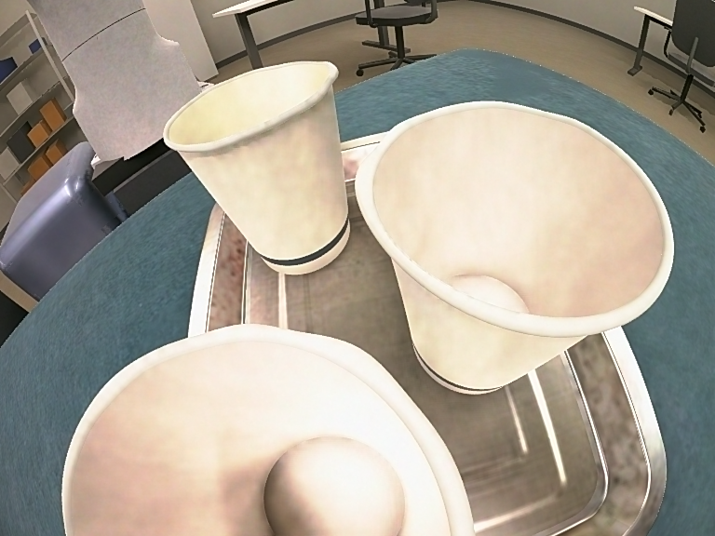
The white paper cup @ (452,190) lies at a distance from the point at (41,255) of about 499 mm.
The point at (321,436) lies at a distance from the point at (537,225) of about 114 mm.
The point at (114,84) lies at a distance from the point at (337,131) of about 280 mm.
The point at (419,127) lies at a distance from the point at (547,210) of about 55 mm.
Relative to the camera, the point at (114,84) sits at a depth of 210 mm.
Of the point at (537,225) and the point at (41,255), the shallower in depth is the point at (537,225).
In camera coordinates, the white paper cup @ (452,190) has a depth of 103 mm.
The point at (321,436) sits 109 mm from the camera.
